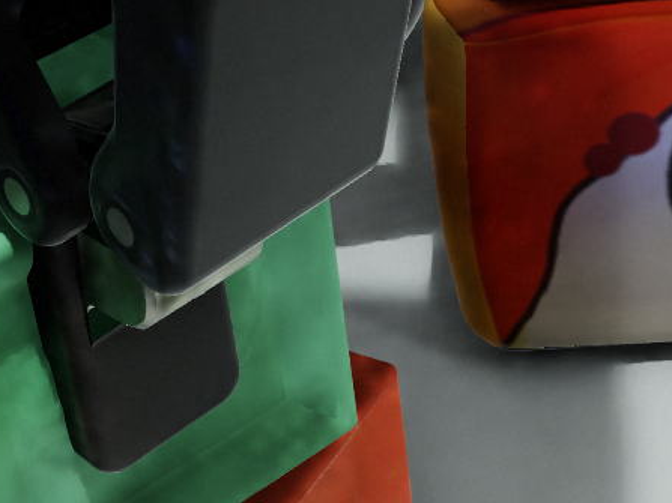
Could you estimate how much farther the spot at x=517, y=29 is from the camera than the spot at x=233, y=322?
[A] 0.024 metres [B] 0.086 metres [C] 0.046 metres [D] 0.013 metres
B
Could you estimate how much farther the spot at x=615, y=281 is from the camera than the spot at x=289, y=263?
[A] 0.173 metres [B] 0.079 metres [C] 0.117 metres
C
Could you estimate how much farther the spot at x=68, y=322 is from the camera than the spot at x=155, y=30?
[A] 0.115 metres [B] 0.240 metres [C] 0.056 metres
C
depth of the spot at x=343, y=93
[A] 0.117 metres [B] 0.064 metres [C] 0.214 metres
C
